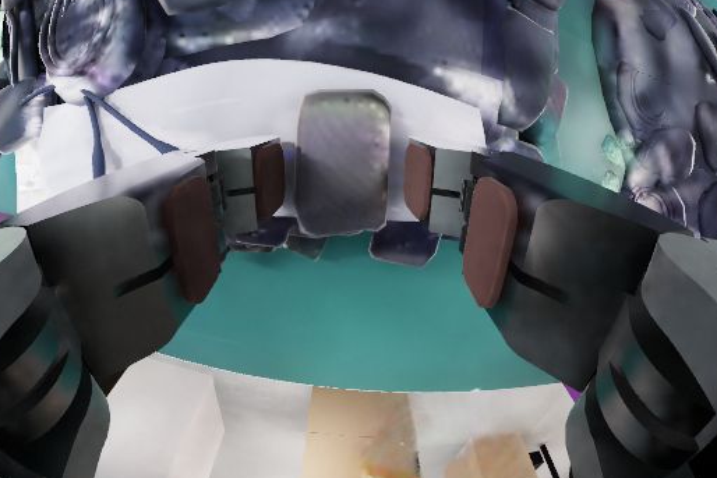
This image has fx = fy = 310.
### For a two-finger grasp, how wide is the rounded rectangular block at [335, 186] in centimeters? Leave out the unit.
4.5

### Can you estimate how long the rounded rectangular block at [335, 186] is in centimeters? Leave out the unit.
7.1

